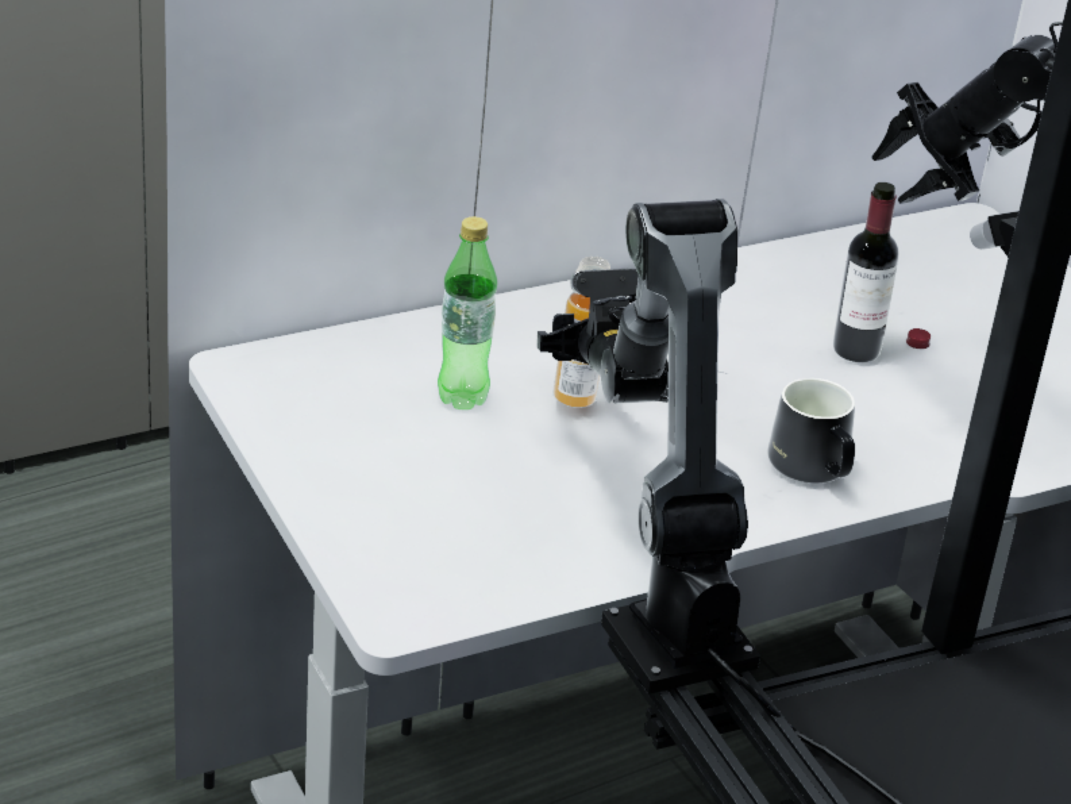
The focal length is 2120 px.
Is the green soda bottle at (465, 362) small enough across to fit a 0.084 m opening?
=> yes
Is the mug small enough across to fit a 0.2 m opening?
=> yes
how far away is the mug from the camera in this shot
Answer in m.
=> The depth is 2.39 m.
How far off is the wine bottle at (871, 312) from whoever took this picture (m)?
=> The camera is 2.61 m from the wine bottle at (871, 312).
Depth estimate for the green soda bottle at (465, 362), please. Answer in m.
=> Depth: 2.50 m.
